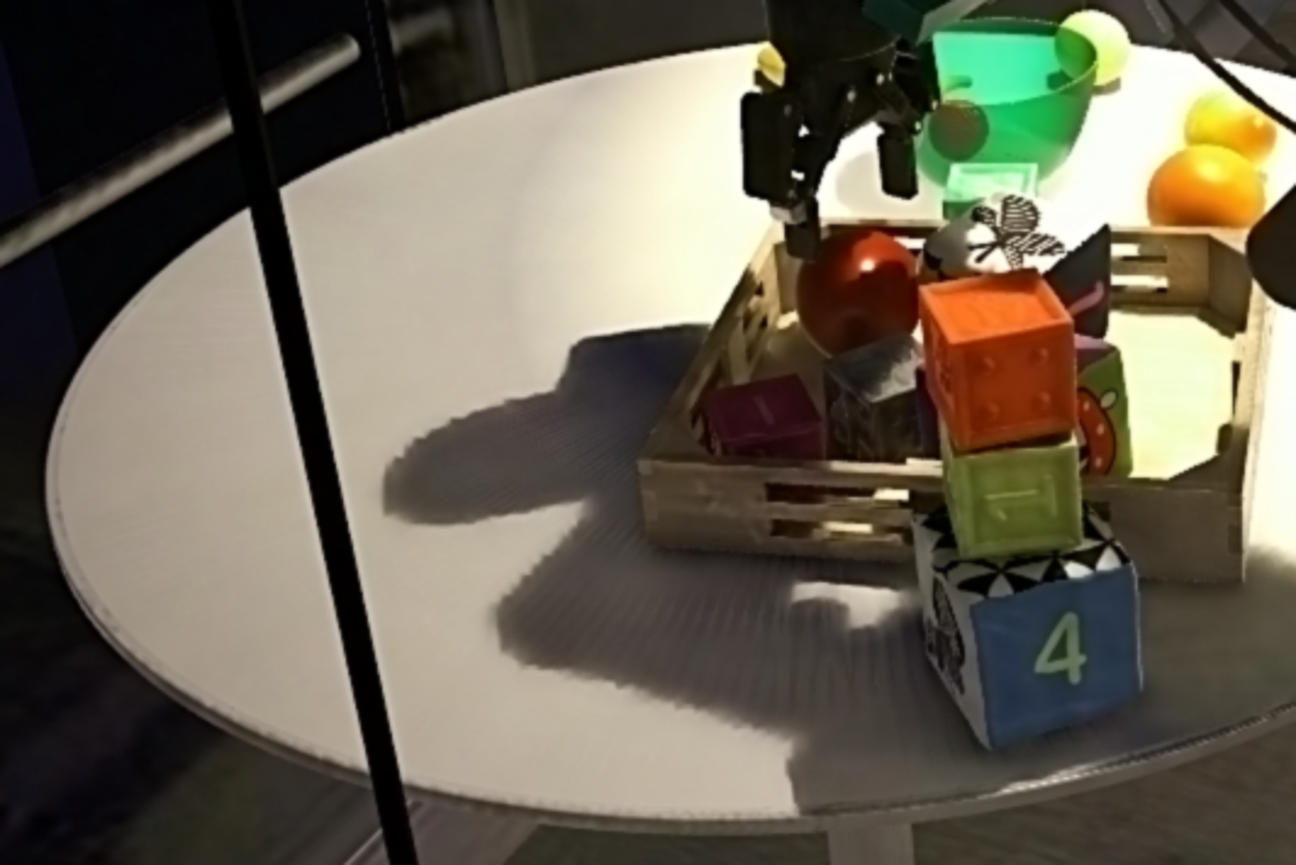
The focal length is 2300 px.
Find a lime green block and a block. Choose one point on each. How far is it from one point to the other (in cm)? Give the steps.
Lime green block: pixel (1038, 500), depth ≈ 99.3 cm
Block: pixel (1009, 378), depth ≈ 97.5 cm
Gap across the image ≈ 5.6 cm
Depth gap = 99.3 − 97.5 = 1.8 cm
Total distance = √(gap across the image² + depth gap²) = √(5.6² + 1.8²) = 5.9 cm
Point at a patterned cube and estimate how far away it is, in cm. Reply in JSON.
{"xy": [1029, 666], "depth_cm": 99.3}
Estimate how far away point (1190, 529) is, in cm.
109.7
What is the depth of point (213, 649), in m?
1.136
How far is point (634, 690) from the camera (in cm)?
107.4
